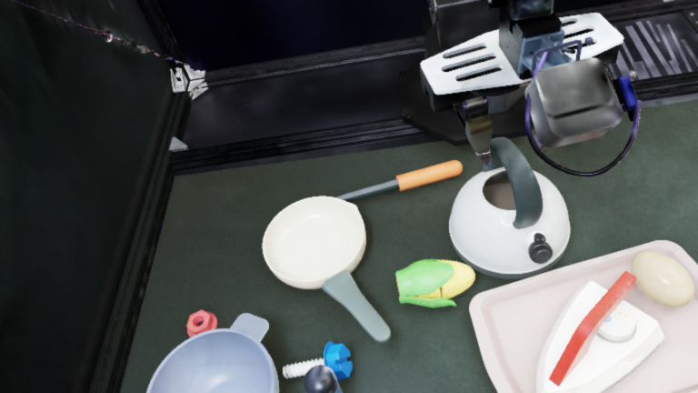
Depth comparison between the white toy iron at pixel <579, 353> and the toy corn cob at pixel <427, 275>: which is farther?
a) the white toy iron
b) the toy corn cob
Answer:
b
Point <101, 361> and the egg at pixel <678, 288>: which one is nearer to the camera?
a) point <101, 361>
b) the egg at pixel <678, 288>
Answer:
b
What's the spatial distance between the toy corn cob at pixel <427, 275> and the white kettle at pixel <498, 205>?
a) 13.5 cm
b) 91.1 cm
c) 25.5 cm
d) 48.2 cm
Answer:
a
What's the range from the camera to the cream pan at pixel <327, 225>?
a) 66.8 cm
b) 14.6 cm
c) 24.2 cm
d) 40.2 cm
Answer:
a
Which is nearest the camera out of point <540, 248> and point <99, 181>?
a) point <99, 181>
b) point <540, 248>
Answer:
b
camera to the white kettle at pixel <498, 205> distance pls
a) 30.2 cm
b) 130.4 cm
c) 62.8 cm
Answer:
c
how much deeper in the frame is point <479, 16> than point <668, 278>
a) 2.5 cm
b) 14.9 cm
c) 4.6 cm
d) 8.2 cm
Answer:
b
